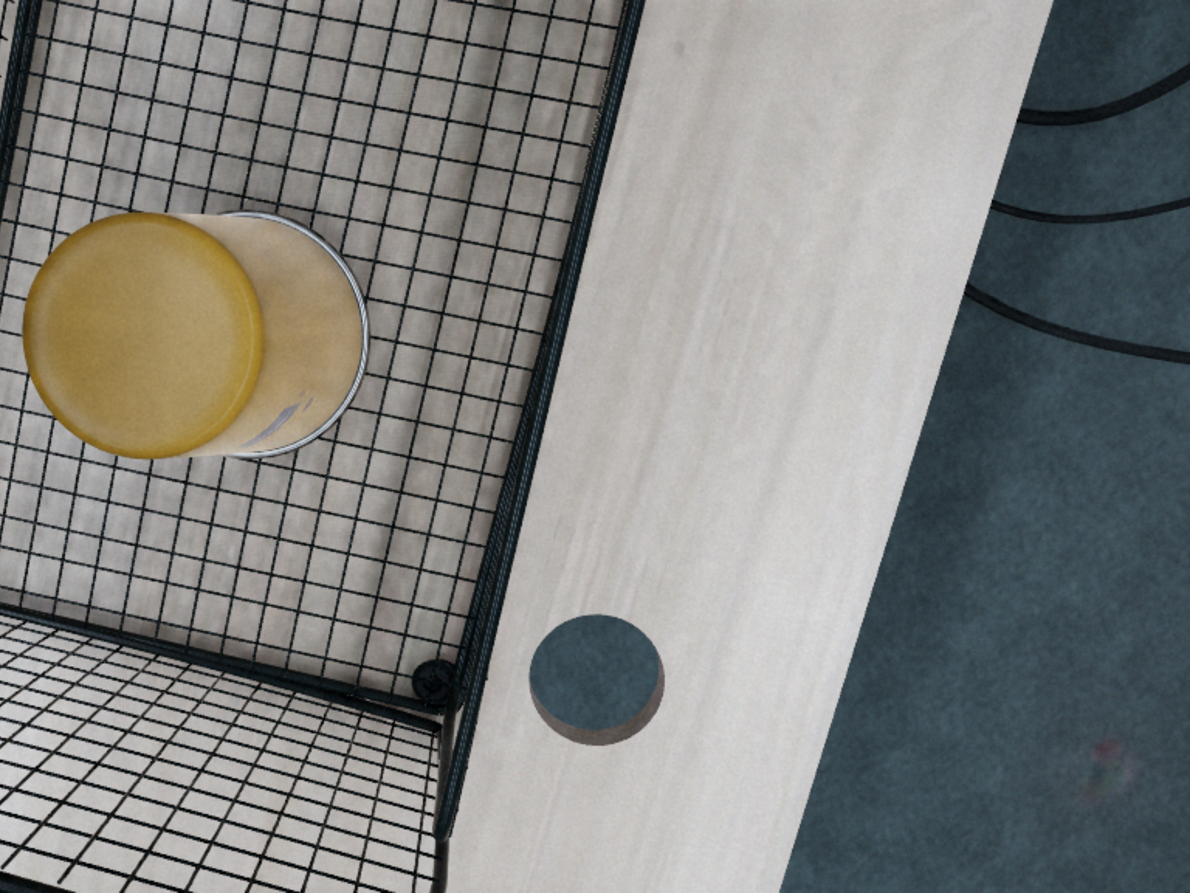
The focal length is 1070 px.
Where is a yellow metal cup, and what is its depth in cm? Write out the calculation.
Pixel: (242, 351)
Opposite edges: (196, 213), (196, 457)
Size in pixels = 457 - 213 = 244 px
Real size ~ 6.1 cm
Depth = focal length * real size / size in pixels = 1070 * 6.1 / 244 = 26.8 cm
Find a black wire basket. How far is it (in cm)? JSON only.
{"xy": [445, 695], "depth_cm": 38.6}
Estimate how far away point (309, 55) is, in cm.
36.4
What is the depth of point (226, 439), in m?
0.279
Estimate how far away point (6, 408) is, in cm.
38.3
